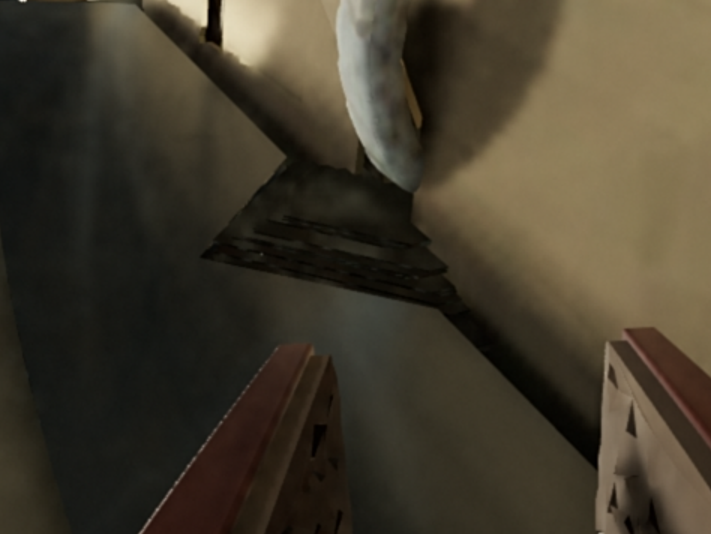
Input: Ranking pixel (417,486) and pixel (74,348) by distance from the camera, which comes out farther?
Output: It would be pixel (74,348).
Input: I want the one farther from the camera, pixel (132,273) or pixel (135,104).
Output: Pixel (135,104) is more distant.
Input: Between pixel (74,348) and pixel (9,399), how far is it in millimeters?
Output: They're about 15mm apart.
